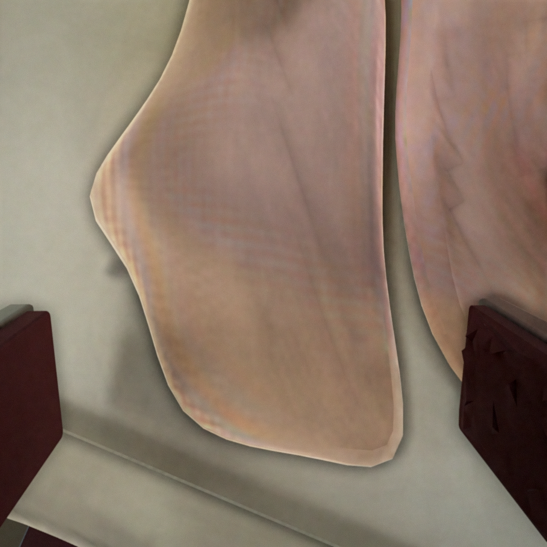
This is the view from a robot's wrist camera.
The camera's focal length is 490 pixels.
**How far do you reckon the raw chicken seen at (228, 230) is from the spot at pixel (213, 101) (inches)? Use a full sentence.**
Measured in 3D, the distance from the raw chicken seen at (228, 230) to the spot at pixel (213, 101) is 0.8 inches.

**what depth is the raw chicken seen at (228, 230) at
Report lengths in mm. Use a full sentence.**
From where the picture was taken, the raw chicken seen at (228, 230) is about 76 millimeters away.

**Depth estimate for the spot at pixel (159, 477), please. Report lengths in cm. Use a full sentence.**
From the viewpoint of this photo, the spot at pixel (159, 477) is 10.2 centimeters away.

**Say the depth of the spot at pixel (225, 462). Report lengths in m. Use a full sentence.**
The z-distance from the camera to the spot at pixel (225, 462) is 0.095 meters.

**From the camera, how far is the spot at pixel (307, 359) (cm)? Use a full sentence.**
Relative to the camera, the spot at pixel (307, 359) sits at a depth of 7.9 centimeters.

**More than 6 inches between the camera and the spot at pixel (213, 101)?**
no

